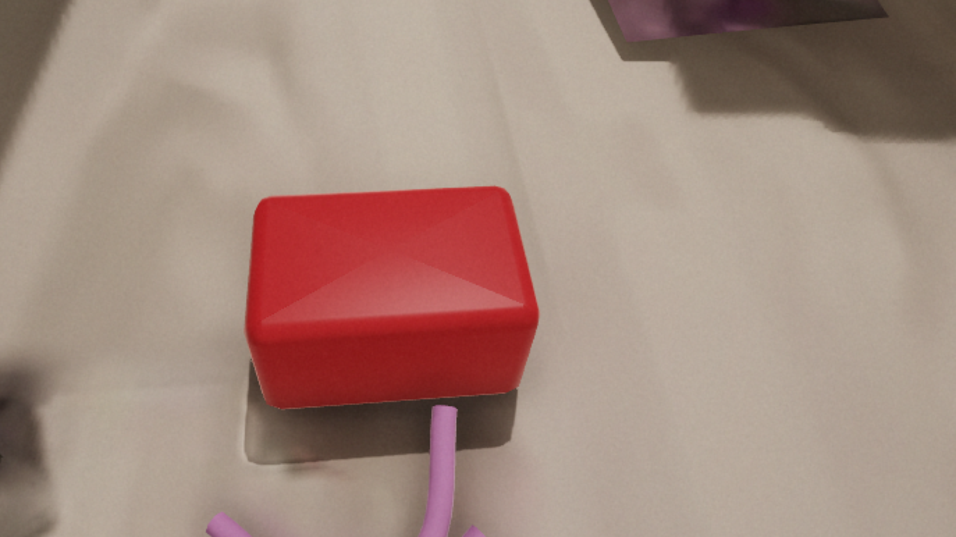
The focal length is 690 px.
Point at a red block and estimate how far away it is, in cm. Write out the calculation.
Location: (471, 326)
Opposite edges: (246, 303), (534, 290)
Span in pixels = √((534 - 246)² + (303 - 290)²) = 288 px
Real span ≈ 6.8 cm
Distance from the camera = focal length · real span / span in pixels = 690 · 6.8 / 288 = 16.3 cm
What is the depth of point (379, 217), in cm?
17.7
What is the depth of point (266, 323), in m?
0.155
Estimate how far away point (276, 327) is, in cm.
15.5
